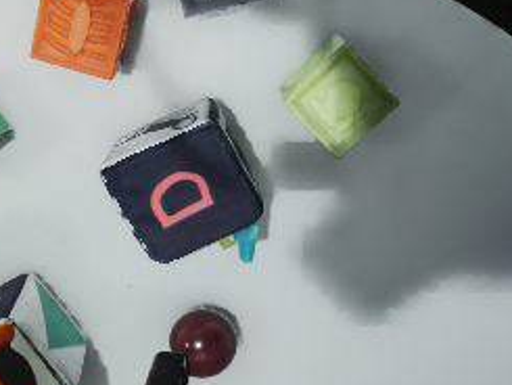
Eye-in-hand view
Looking through the camera, the light green building block seen at (x=329, y=84) is about 48.4 centimetres away.
From the image, the width of the light green building block seen at (x=329, y=84) is estimated at 5.5 centimetres.
